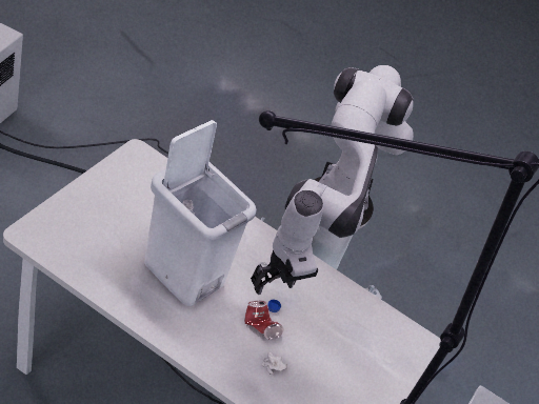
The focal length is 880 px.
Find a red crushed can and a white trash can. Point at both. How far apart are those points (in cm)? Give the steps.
Red crushed can: pixel (257, 319), depth ≈ 248.8 cm
White trash can: pixel (221, 227), depth ≈ 226.5 cm
Offset across the image ≈ 27.9 cm
Depth offset = 248.8 − 226.5 = 22.3 cm
Total distance = √(offset across the image² + depth offset²) = √(27.9² + 22.3²) = 35.7 cm
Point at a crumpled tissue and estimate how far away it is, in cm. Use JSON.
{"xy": [272, 364], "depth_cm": 241.3}
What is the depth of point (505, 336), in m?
3.727
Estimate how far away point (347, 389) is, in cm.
243.1
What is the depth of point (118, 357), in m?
3.199
